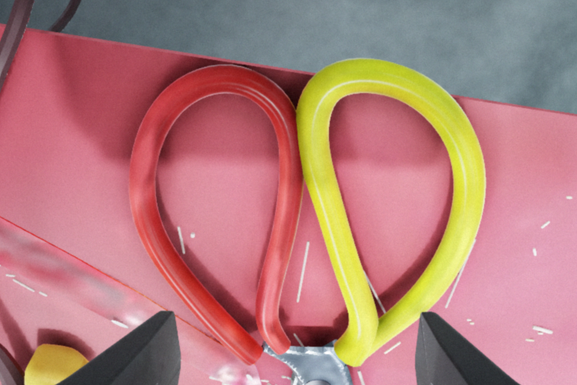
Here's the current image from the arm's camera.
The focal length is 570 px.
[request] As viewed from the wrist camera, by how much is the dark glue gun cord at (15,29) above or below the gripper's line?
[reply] Up: 5 cm.
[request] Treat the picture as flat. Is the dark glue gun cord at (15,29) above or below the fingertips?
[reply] Above.
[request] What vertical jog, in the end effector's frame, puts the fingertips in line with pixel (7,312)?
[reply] Down: 6 cm.
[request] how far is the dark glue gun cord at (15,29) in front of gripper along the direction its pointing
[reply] 5 cm.
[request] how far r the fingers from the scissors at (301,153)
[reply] 6 cm.
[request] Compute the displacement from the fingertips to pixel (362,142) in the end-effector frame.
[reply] Right: 2 cm, up: 2 cm, forward: 6 cm.
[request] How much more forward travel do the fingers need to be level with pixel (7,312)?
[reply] 7 cm.
